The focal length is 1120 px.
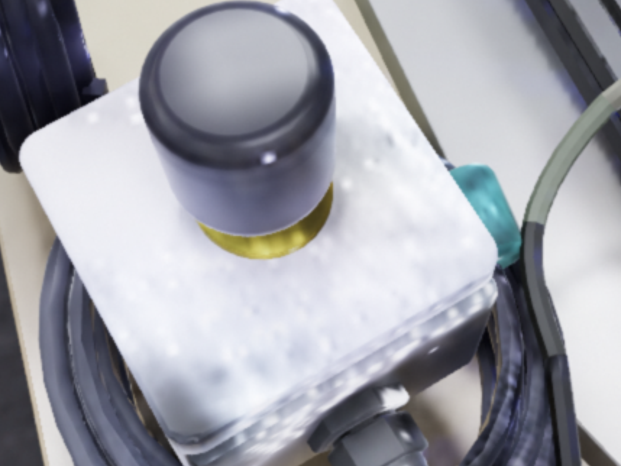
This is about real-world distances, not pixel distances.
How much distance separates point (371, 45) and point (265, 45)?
19.1 centimetres

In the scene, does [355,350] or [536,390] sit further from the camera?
[536,390]

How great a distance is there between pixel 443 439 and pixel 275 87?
0.478ft

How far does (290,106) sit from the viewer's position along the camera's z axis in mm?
185

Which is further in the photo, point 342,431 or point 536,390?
point 536,390

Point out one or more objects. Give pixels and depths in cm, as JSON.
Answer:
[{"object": "emergency stop button box", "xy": [319, 295], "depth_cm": 22.1}]

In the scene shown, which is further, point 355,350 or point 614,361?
point 614,361

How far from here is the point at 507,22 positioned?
362 mm

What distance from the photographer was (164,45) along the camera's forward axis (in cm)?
19.1

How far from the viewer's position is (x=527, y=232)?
28.0 cm

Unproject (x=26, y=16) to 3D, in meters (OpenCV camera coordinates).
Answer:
(-0.064, -0.048, 0.251)

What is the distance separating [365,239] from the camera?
0.23 m

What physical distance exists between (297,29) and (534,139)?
16.3 centimetres

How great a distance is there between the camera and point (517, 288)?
0.29 meters

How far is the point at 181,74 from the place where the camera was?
0.19 metres

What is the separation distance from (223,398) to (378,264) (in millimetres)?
41

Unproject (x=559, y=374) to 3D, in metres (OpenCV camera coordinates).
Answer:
(0.059, 0.033, 0.263)

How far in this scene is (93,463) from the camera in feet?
0.86
